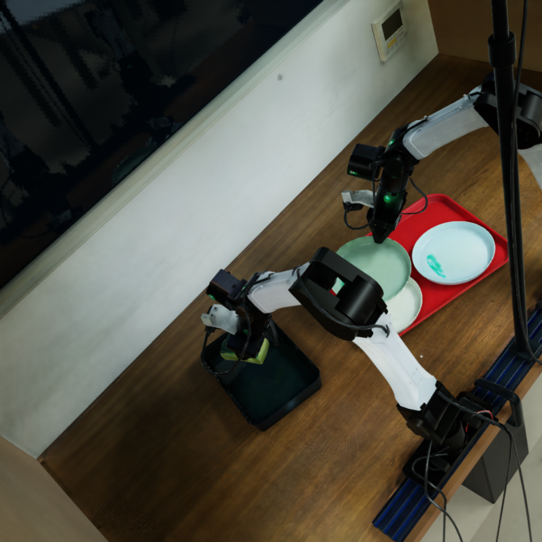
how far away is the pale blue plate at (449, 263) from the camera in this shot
The z-distance from the camera to the pale blue plate at (449, 263) is 1.58 m.
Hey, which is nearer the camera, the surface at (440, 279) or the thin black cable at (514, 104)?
Of the two, the surface at (440, 279) and the thin black cable at (514, 104), the one nearest the camera is the thin black cable at (514, 104).
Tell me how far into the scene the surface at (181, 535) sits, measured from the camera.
From the viewpoint of this photo, the surface at (181, 535) is 1.37 m away.
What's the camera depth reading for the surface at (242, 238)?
By my estimate, the surface at (242, 238) is 1.83 m from the camera.
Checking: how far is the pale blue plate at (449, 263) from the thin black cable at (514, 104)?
The actual distance between the pale blue plate at (449, 263) and the thin black cable at (514, 104) is close to 0.69 m.
